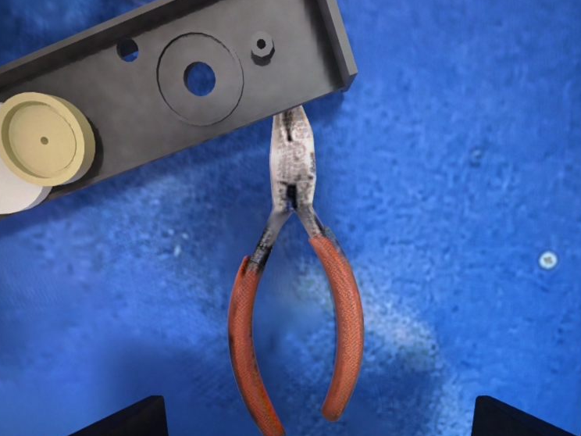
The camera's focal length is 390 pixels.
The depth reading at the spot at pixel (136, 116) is 11.1 centimetres.
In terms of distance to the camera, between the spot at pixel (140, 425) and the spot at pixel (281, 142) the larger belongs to the spot at pixel (281, 142).
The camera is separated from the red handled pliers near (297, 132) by 12.0 centimetres.
